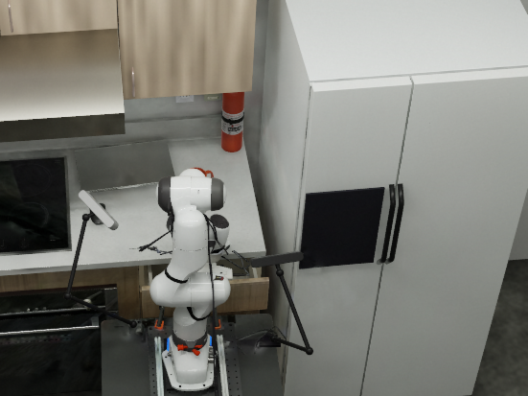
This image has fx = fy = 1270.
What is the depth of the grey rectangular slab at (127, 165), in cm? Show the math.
Actual size: about 35.8 cm
Opposite edges: (77, 172), (171, 160)
Size in the image = sqrt((171 - 77)^2 + (172 - 160)^2) = 95 px
Distance = focal length * actual size / size in the image = 1270 * 35.8 / 95 = 478.6 cm
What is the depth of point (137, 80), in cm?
426.2
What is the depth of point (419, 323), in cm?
463.8
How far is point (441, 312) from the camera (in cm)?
460.5
